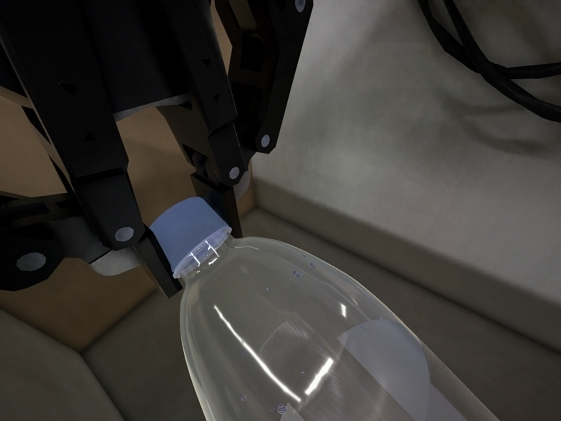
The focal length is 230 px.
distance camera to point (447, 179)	0.175 meters
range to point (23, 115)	0.123 meters
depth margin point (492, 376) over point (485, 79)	0.082 meters
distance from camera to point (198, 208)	0.096 meters
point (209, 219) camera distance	0.096 meters
